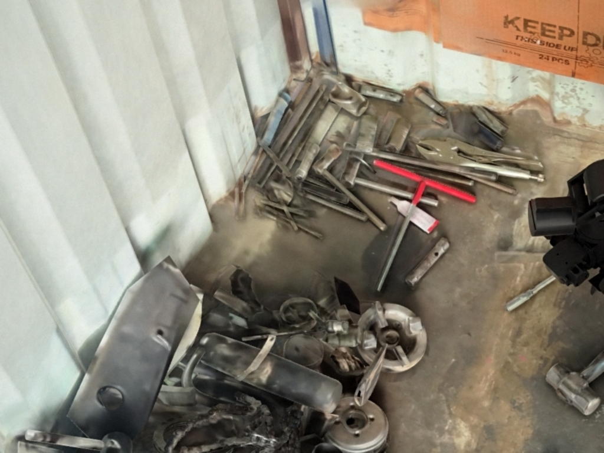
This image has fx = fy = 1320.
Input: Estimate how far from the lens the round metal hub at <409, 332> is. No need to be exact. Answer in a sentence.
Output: It's 213 centimeters away.
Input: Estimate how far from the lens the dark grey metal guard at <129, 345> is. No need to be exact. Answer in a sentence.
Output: It's 201 centimeters away.
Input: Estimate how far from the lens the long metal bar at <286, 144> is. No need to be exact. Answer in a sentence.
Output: It's 240 centimeters away.
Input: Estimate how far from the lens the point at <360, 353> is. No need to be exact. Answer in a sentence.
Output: It's 211 centimeters away.
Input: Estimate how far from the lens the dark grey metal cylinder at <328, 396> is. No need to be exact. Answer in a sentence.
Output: It's 201 centimeters away.
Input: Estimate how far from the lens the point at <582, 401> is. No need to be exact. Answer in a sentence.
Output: It's 202 centimeters away.
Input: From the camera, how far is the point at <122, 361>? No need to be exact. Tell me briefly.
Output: 200 centimeters from the camera.
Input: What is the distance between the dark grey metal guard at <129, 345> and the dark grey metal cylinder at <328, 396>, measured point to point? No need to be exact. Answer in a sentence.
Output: I get 31 centimeters.
